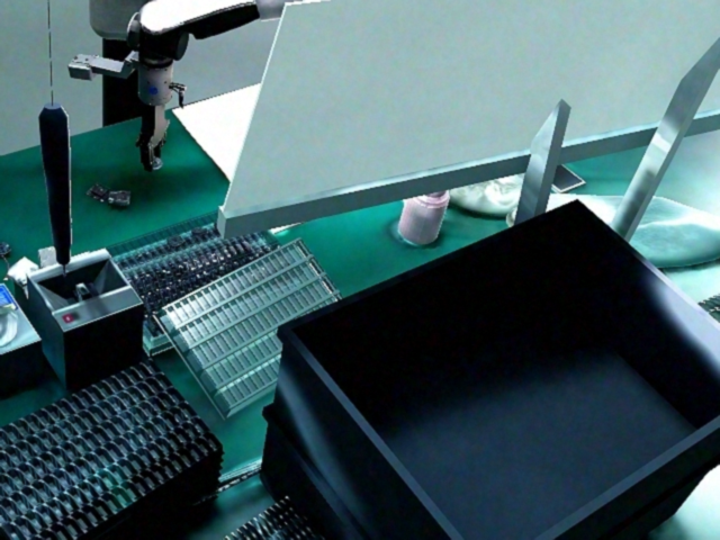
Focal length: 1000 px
1. how far apart the box-shaped machine located at (x=90, y=312) and the dark electric screwdriver located at (x=56, y=127)
Measure in cm.
28 centimetres
2. How far is the gridded rectangular slab located at (x=248, y=356) beyond the dark electric screwdriver located at (x=56, y=127) as seen from the camera in cm?
22 centimetres
3. Distance of the gridded rectangular slab located at (x=248, y=356) relative to the spot at (x=585, y=236) in cm?
56 centimetres
